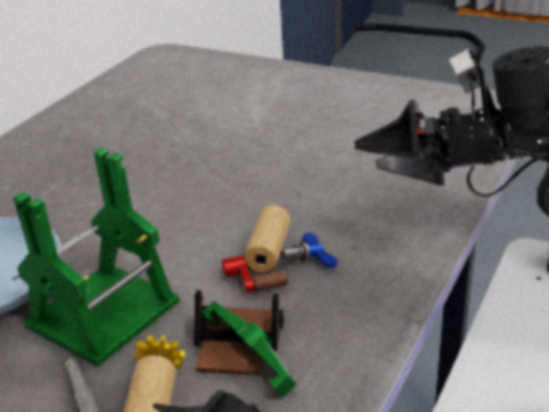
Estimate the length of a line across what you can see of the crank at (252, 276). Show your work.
Physical size: about 7.2 cm
Edges: (222, 266), (279, 286)
Size in pixels = sqrt((279 - 222)^2 + (286 - 266)^2) = 60 px
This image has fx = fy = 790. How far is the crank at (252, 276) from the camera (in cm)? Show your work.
Depth = focal length * physical size / size in pixels = 790 * 7.2 / 60 = 94.8 cm
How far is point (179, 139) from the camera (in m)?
1.232
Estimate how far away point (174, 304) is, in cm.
89.4
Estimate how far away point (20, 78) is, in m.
1.292
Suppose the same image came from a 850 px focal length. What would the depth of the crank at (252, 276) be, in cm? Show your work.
Depth = focal length * physical size / size in pixels = 850 * 7.2 / 60 = 102.0 cm
